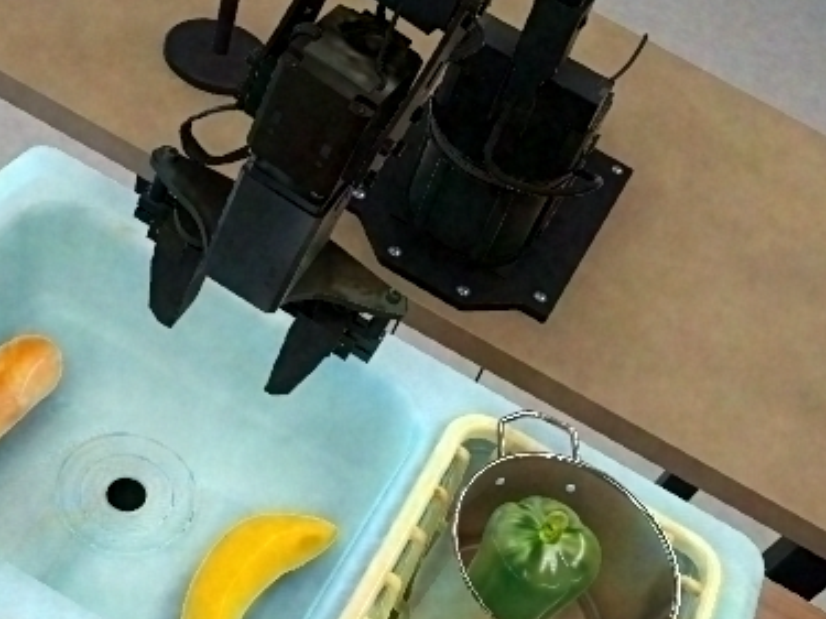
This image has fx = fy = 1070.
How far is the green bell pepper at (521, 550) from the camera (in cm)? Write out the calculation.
True size: about 4.7 cm
Edges: (488, 517), (572, 601)
Size in the image = sqrt((572 - 488)^2 + (601 - 517)^2) = 119 px
Depth = focal length * true size / size in the image = 1070 * 4.7 / 119 = 42.3 cm
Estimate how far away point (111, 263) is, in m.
0.495
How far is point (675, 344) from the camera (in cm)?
71.1
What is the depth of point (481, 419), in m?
0.464
